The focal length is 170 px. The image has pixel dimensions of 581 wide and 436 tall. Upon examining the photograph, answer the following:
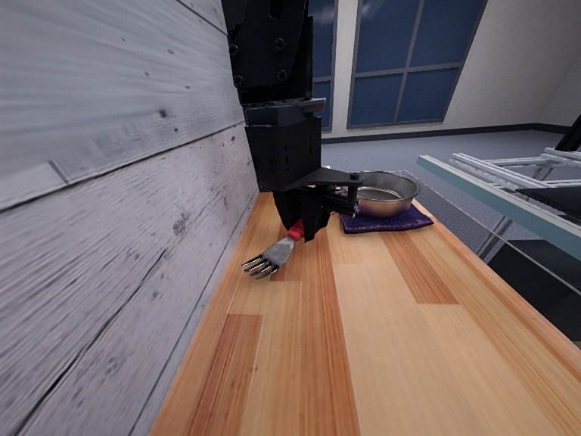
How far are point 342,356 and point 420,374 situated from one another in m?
0.045

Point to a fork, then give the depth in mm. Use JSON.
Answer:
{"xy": [281, 252], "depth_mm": 155}

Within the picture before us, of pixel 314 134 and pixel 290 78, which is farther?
pixel 314 134

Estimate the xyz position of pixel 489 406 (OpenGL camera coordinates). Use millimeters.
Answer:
(103, -98, -90)

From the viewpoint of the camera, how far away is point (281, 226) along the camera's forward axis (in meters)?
0.232

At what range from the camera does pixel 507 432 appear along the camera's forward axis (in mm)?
83

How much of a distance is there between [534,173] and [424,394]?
64.2cm

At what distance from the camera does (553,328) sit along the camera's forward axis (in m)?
0.115

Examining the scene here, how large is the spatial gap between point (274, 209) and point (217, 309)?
159 mm

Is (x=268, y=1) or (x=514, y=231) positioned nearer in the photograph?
(x=268, y=1)

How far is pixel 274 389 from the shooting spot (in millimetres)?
102

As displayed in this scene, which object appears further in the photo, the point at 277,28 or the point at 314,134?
the point at 314,134

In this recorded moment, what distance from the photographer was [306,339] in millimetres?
122

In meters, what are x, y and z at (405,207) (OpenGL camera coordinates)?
(0.141, 0.013, -0.211)

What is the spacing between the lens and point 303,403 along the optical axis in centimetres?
9.6

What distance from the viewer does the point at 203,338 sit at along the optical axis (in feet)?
0.417

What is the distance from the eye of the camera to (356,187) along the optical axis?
0.373 ft

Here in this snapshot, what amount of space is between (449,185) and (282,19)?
203.7 centimetres
